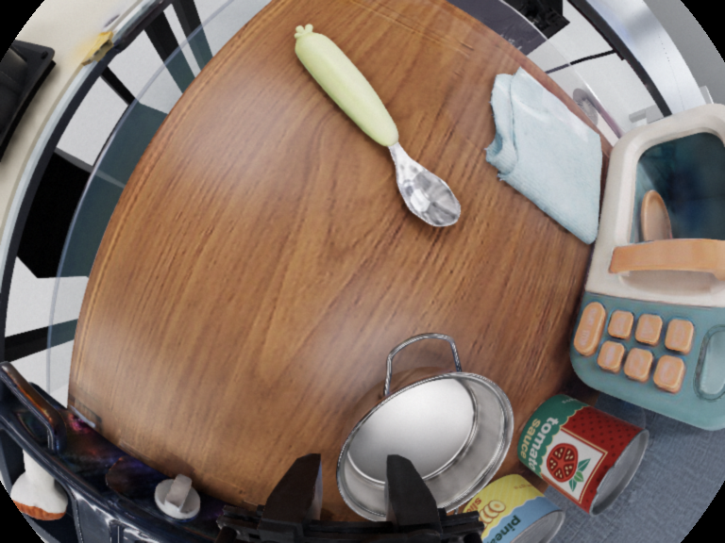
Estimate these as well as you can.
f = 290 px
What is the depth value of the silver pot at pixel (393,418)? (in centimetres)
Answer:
14.7 centimetres
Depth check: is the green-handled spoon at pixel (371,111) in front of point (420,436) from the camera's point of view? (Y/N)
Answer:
Y
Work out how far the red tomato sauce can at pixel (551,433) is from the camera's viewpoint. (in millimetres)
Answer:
145 millimetres
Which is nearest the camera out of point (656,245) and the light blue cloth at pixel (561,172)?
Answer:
point (656,245)
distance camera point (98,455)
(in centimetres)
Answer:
9.4 centimetres
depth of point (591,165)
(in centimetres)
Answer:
17.5 centimetres
